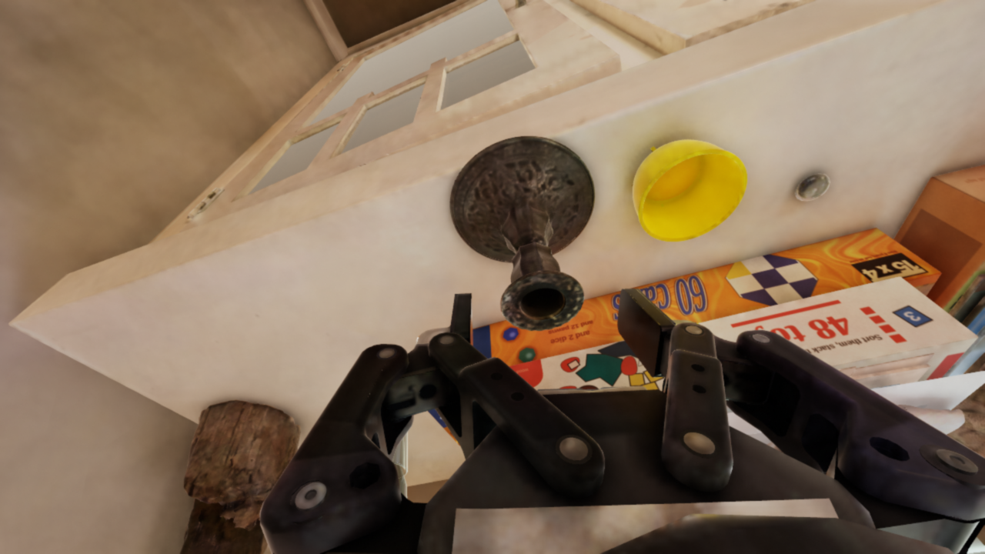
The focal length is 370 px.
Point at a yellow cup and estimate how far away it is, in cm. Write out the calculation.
Pixel: (662, 195)
Opposite edges: (678, 140), (701, 234)
Size in pixels = √((701 - 678)² + (234 - 140)²) = 97 px
True size ≈ 5.9 cm
Depth = focal length · true size / size in pixels = 370 · 5.9 / 97 = 22.5 cm
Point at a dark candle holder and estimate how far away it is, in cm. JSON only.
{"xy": [498, 212], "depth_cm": 22.5}
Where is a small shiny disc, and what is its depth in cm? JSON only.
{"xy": [820, 181], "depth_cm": 23.4}
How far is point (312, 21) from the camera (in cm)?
95.9
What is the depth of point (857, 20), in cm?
19.2
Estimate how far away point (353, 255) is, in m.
0.27
